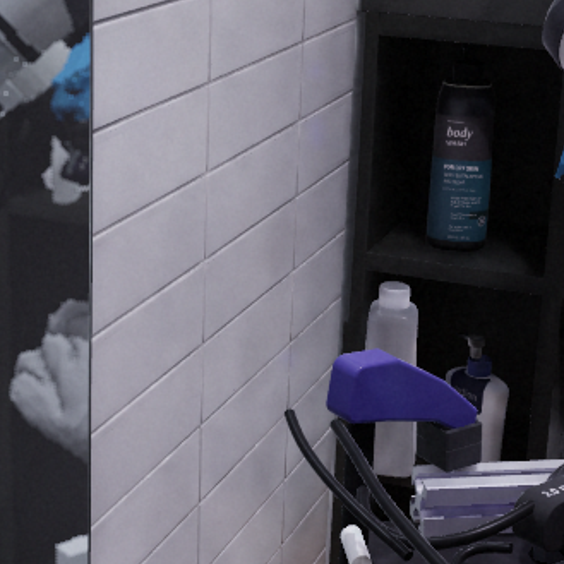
How long is the body wash bottle at [462, 198], measured along its longest visible side? Answer in a sentence.

It measures roughly 0.6 feet.

Let's figure out how wide the body wash bottle at [462, 198] is. Tell me briefly.

About 0.2 feet.

Please tell me the depth of the body wash bottle at [462, 198] as seen from the camera. Tell me briefly.

Roughly 5.3 feet from the viewpoint.

